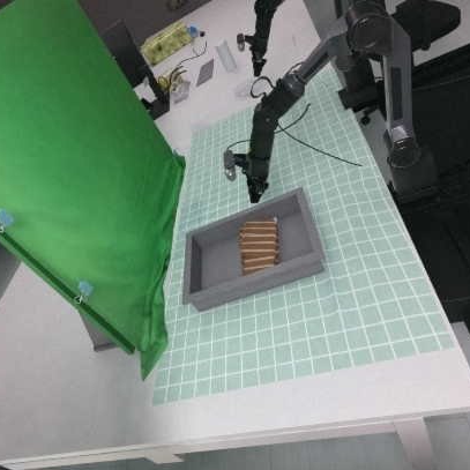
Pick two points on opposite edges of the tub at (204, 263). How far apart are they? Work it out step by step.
Actual size: about 37.2 cm
Edges: (183, 272), (316, 228)
Size in pixels = sqrt((316 - 183)^2 + (272 - 228)^2) = 140 px
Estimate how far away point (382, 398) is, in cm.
67.0
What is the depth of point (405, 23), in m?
2.13
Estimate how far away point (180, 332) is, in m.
1.00
